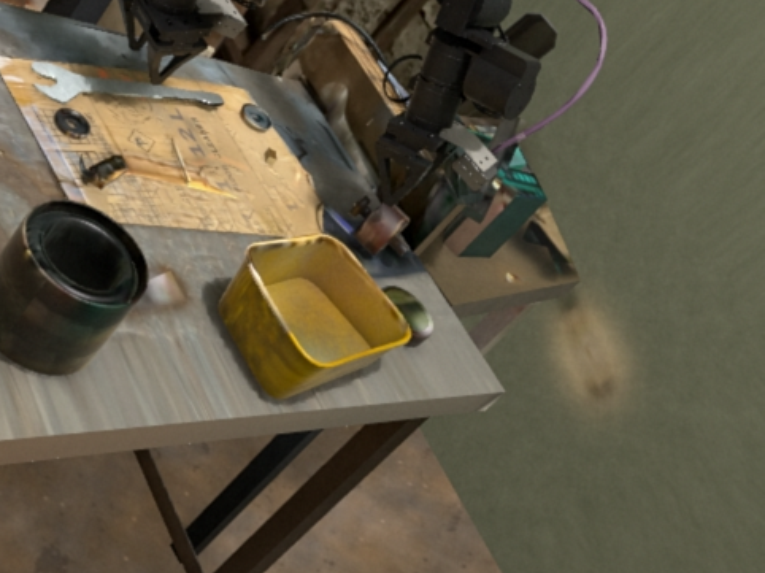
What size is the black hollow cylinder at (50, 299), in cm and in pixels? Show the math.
Physical size ≈ 15.2 cm
Edge pixels: (8, 357), (112, 217)
Size in pixels = sqrt((112 - 8)^2 + (357 - 217)^2) = 174 px
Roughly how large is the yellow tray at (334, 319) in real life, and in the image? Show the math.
Physical size ≈ 15.6 cm
Edge pixels: (269, 241), (345, 374)
Size in pixels = sqrt((345 - 269)^2 + (374 - 241)^2) = 153 px
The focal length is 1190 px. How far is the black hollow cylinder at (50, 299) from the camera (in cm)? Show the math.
Depth = focal length * physical size / size in pixels = 1190 * 15.2 / 174 = 104.0 cm
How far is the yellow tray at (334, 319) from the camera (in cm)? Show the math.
Depth = focal length * physical size / size in pixels = 1190 * 15.6 / 153 = 121.3 cm
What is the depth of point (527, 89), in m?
1.316
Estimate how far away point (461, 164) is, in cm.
135.9
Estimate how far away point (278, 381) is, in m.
1.143
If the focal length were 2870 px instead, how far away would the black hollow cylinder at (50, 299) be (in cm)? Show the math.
Depth = focal length * physical size / size in pixels = 2870 * 15.2 / 174 = 250.7 cm
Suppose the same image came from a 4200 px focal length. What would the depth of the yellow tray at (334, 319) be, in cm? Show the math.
Depth = focal length * physical size / size in pixels = 4200 * 15.6 / 153 = 428.2 cm
